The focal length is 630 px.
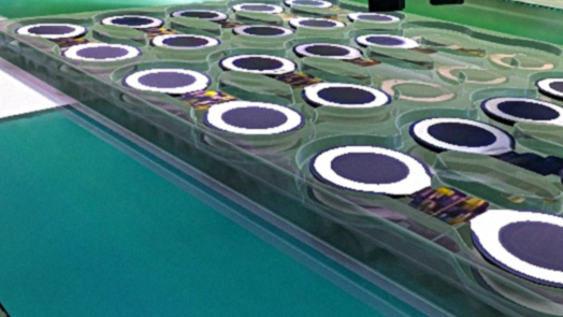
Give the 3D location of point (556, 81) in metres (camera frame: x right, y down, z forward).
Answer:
(0.152, -0.043, 0.344)

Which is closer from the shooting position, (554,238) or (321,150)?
(554,238)

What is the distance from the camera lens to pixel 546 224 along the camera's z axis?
191mm

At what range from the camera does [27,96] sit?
34.6 cm

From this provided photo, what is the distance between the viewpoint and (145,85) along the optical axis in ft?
1.003

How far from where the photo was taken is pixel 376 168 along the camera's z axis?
0.739 feet

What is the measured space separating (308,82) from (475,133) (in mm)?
98

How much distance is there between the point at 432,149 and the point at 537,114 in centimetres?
7.3

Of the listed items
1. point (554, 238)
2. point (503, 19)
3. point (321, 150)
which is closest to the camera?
point (554, 238)

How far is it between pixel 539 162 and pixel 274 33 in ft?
0.749

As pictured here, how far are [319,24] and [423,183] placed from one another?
0.270 metres

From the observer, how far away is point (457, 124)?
27.2cm

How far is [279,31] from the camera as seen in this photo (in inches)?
16.97

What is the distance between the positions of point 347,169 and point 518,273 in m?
0.075

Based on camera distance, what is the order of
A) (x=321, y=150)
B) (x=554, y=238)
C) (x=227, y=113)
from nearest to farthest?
1. (x=554, y=238)
2. (x=321, y=150)
3. (x=227, y=113)

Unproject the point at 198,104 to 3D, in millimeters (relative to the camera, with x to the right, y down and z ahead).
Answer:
(-38, -24, 287)

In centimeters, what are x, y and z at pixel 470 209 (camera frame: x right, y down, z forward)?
(6.1, 1.6, 20.1)

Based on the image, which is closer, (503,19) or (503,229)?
(503,229)

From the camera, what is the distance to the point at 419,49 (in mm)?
405

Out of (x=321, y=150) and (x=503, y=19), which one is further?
(x=503, y=19)

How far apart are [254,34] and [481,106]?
0.176 metres

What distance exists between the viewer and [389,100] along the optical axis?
300 millimetres

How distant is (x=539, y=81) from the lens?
34.2 centimetres
